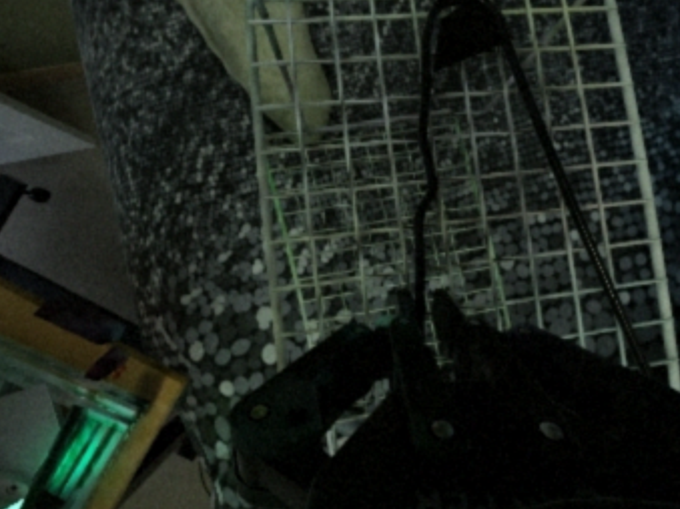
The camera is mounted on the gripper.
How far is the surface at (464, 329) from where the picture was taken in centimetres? Roughly 11.3 centimeters from the viewpoint.
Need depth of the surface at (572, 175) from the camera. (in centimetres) Roughly 51.4 centimeters.
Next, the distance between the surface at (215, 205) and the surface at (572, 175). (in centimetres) ~64.9 centimeters
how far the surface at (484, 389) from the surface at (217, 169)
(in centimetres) Just about 56.5 centimeters.
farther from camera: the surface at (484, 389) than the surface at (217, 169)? No
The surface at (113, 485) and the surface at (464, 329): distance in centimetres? roughly 72.4 centimeters
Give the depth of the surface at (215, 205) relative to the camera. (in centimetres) Looks like 55.8 centimeters.
